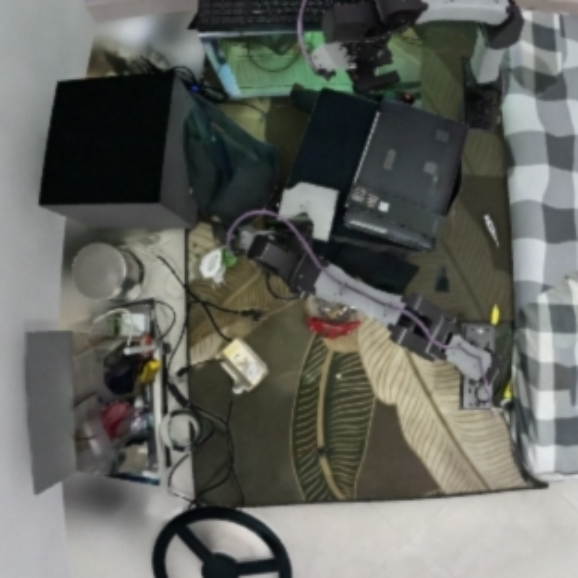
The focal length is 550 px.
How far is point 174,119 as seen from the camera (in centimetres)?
121.2

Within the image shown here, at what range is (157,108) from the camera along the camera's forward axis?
3.842 ft

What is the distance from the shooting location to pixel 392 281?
1.396 metres

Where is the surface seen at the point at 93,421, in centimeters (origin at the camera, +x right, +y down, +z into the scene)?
(-54.8, 36.1, 142.9)

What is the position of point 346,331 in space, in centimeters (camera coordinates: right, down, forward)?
(14.5, 10.8, 138.0)

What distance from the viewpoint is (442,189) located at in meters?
1.221

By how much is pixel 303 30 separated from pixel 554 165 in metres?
0.770

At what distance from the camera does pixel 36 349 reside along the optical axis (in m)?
1.248

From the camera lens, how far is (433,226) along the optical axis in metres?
1.201

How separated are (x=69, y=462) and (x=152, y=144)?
2.854ft

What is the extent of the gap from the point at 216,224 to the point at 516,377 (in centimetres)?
89.3

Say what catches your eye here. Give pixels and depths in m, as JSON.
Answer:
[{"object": "black box", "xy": [113, 120], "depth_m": 1.179}, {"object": "black keyboard", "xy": [216, 12], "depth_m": 1.101}, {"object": "dark grey laptop", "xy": [390, 161], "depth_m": 1.232}, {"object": "dark blue-grey bag", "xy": [224, 185], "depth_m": 1.398}, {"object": "white square slab", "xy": [324, 205], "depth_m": 1.250}, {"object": "cylindrical container", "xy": [108, 270], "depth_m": 1.294}]

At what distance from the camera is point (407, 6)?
78.5cm

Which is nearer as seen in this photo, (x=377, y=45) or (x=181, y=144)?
(x=377, y=45)

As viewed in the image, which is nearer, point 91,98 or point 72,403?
point 91,98

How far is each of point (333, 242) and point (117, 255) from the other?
548mm

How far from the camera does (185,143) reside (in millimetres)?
1295

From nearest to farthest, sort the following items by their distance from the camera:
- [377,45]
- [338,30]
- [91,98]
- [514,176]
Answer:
[338,30], [377,45], [91,98], [514,176]
